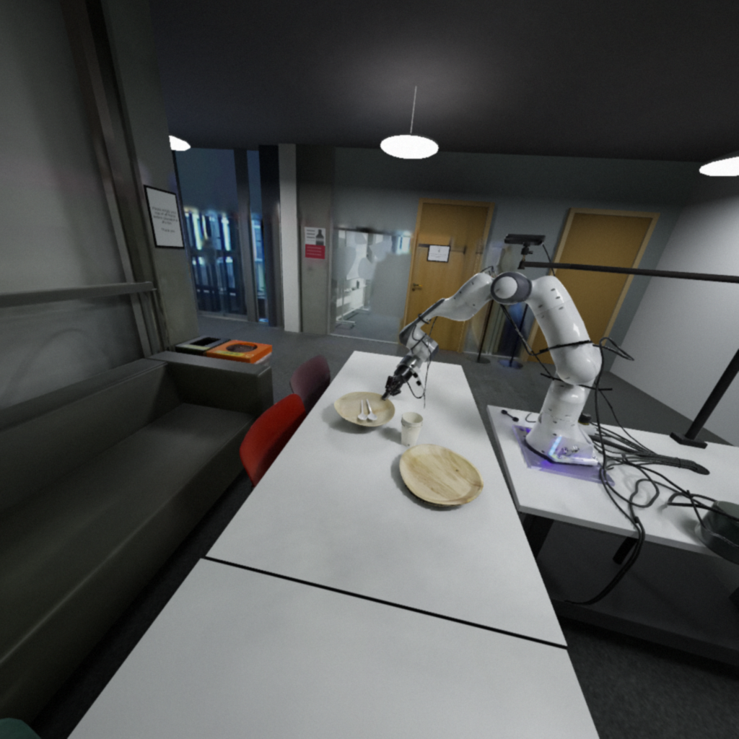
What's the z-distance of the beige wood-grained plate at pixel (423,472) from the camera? 0.891 meters.
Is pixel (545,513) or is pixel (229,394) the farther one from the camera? Pixel (229,394).
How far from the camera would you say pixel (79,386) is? 1.366 meters.
